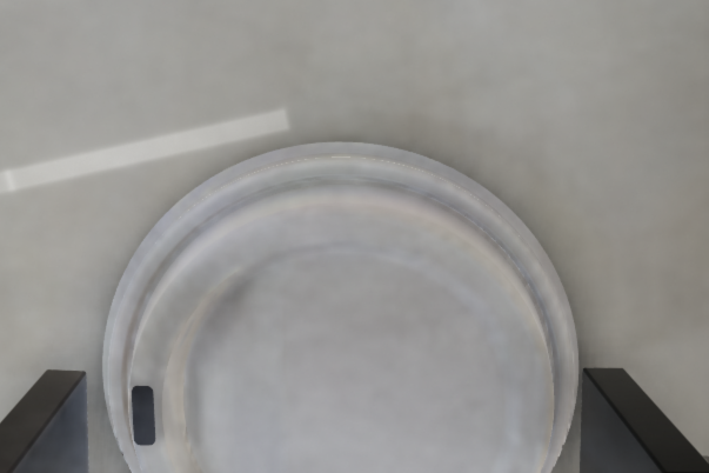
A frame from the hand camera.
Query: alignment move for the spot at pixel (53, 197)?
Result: Needs 5.3 cm to the left and 3.8 cm up to point at the spot at pixel (53, 197).
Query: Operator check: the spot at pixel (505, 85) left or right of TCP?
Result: The spot at pixel (505, 85)? right.
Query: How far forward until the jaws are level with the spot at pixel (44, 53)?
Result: That'd be 0.6 cm.
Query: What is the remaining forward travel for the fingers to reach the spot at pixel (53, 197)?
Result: Approximately 0.6 cm.
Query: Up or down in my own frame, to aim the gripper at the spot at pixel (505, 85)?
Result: In the gripper frame, pointing straight at the spot at pixel (505, 85) requires the gripper to move up.
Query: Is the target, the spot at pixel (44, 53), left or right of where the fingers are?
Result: I'd say left.
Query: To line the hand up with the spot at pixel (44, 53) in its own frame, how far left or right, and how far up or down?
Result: The alignment correction needed for the spot at pixel (44, 53) in the tool frame is 5.4 cm to the left and 6.5 cm up.
